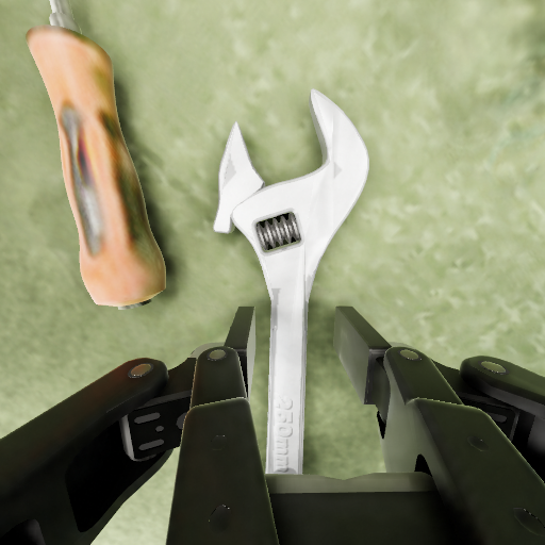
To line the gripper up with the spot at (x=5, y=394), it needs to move 0.17 m to the left.
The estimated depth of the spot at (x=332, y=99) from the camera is 0.10 m.
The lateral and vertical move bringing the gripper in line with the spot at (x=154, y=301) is 0.08 m to the left and 0.01 m up.
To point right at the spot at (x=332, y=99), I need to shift 0.02 m to the right and 0.11 m up.
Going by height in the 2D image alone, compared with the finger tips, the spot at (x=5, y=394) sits lower.
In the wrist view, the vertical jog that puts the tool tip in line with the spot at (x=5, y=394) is 0.05 m down.
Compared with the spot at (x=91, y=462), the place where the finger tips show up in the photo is higher.
